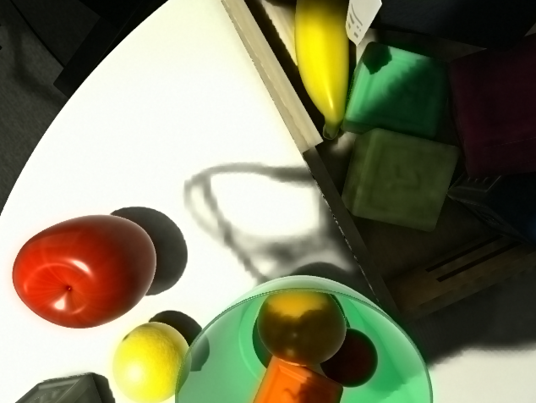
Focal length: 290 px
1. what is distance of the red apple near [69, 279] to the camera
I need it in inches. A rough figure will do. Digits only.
7
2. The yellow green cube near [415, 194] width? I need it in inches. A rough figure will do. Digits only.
3
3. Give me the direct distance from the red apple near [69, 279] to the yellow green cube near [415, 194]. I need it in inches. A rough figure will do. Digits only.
8
